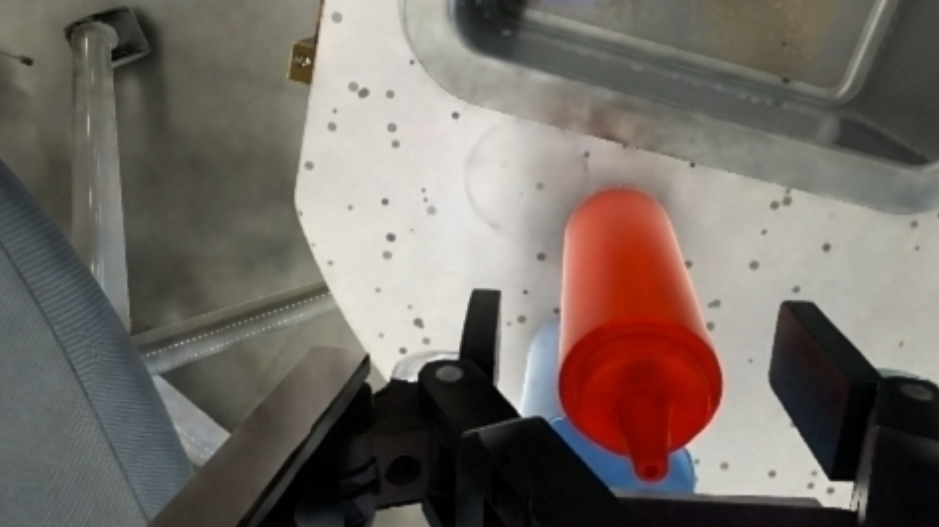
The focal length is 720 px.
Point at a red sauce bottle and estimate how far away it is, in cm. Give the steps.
Pixel: (625, 352)
Edges: (561, 335), (710, 335)
Size in pixels = 710 - 561 = 149 px
Physical size ≈ 3.2 cm
Distance = focal length * physical size / size in pixels = 720 * 3.2 / 149 = 15.5 cm
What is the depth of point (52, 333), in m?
0.377
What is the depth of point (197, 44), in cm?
76.2
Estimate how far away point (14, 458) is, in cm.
40.5
